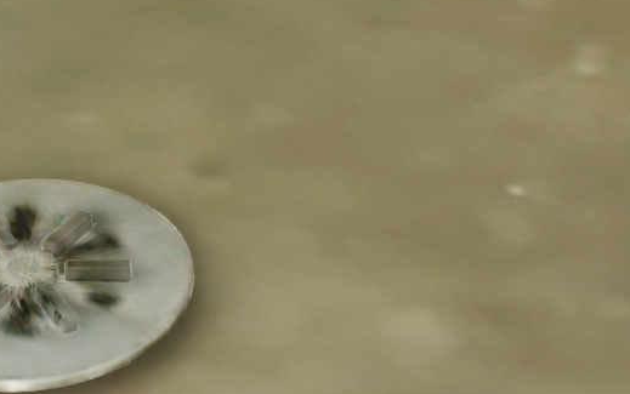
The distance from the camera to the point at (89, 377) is 505 mm.
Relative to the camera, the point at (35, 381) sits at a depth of 503 mm.
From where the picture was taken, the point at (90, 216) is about 536 mm away.
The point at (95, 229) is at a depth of 537 mm.
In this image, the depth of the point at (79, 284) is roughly 524 mm.
